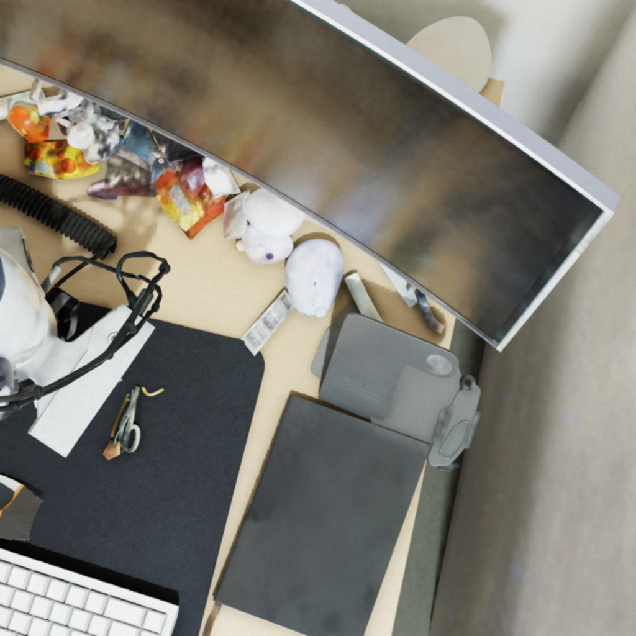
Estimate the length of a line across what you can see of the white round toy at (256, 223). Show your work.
Actual size ~ 8.4 cm
Endpoints: (224, 204), (293, 246)
Size in pixels = sqrt((293 - 224)**2 + (246 - 204)**2) = 81 px
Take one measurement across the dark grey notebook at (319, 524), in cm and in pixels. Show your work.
Actual size ~ 21.2 cm
Endpoints: (283, 627), (358, 418)
Size in pixels = sqrt((358 - 283)**2 + (627 - 418)**2) = 222 px
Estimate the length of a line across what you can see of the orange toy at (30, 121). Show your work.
Actual size ~ 4.5 cm
Endpoints: (15, 105), (47, 139)
Size in pixels = sqrt((47 - 15)**2 + (139 - 105)**2) = 47 px
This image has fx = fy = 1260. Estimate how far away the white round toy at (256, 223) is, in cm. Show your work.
Depth = focal length * actual size / size in pixels = 1260 * 8.4 / 81 = 130.7 cm
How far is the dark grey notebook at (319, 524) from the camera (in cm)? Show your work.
Depth = focal length * actual size / size in pixels = 1260 * 21.2 / 222 = 120.3 cm
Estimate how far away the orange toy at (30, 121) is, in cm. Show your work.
Depth = focal length * actual size / size in pixels = 1260 * 4.5 / 47 = 120.6 cm
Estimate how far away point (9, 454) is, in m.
1.234
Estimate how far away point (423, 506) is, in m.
1.983
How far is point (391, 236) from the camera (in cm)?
111.0
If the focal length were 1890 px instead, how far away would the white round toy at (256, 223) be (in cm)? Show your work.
Depth = focal length * actual size / size in pixels = 1890 * 8.4 / 81 = 196.0 cm
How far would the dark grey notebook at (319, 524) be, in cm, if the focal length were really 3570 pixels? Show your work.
Depth = focal length * actual size / size in pixels = 3570 * 21.2 / 222 = 340.9 cm
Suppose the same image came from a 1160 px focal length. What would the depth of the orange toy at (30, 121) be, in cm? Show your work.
Depth = focal length * actual size / size in pixels = 1160 * 4.5 / 47 = 111.1 cm
